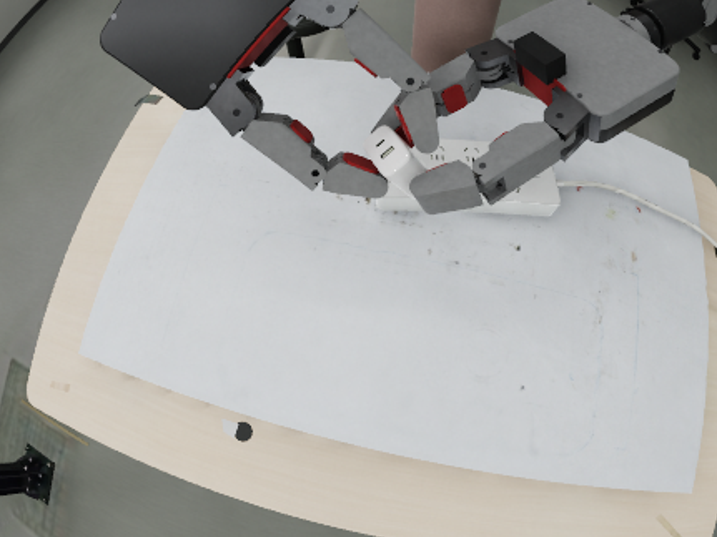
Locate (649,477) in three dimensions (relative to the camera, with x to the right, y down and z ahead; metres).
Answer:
(0.336, 0.227, 0.308)

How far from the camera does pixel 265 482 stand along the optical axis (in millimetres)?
351

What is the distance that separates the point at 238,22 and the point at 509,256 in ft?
1.15

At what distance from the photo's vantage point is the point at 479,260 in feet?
1.35

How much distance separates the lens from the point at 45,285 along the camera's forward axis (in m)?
1.27

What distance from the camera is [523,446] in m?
0.34

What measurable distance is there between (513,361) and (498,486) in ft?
0.44

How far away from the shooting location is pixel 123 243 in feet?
1.46

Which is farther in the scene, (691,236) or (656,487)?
(691,236)

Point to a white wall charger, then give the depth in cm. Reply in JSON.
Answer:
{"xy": [390, 145], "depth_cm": 29.4}

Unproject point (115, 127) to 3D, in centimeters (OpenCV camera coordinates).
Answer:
(-116.2, -72.0, 155.4)

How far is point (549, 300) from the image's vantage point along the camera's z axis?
39.1 centimetres

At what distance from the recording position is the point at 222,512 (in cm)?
95.6

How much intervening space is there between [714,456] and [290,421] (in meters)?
0.56

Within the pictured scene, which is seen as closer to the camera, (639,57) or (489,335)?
(639,57)

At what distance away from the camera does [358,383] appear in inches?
14.58

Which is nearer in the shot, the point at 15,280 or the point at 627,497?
the point at 627,497

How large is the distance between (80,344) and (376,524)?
1.411 ft
